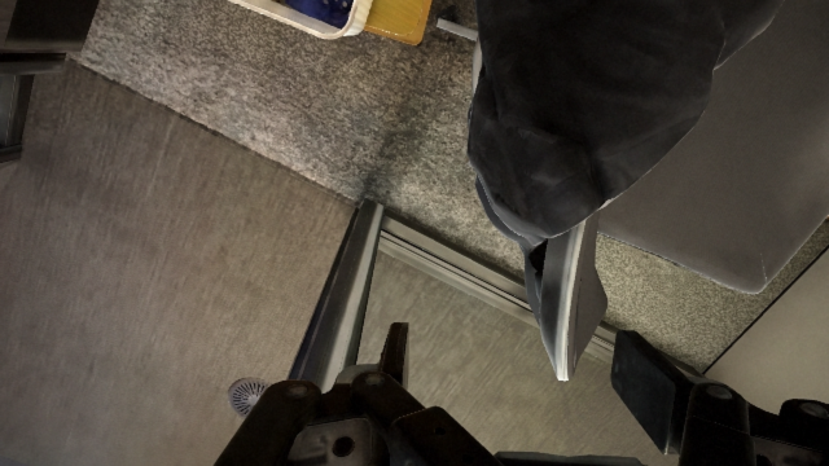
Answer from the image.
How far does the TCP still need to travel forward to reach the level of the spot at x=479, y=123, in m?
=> approximately 0.071 m
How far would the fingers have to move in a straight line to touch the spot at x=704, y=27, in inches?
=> approximately 5.2 in
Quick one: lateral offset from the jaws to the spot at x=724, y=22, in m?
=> right: 0.078 m
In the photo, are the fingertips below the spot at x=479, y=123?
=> yes
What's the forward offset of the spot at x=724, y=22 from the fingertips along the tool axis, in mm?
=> approximately 24 mm
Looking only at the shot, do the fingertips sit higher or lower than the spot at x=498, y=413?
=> higher
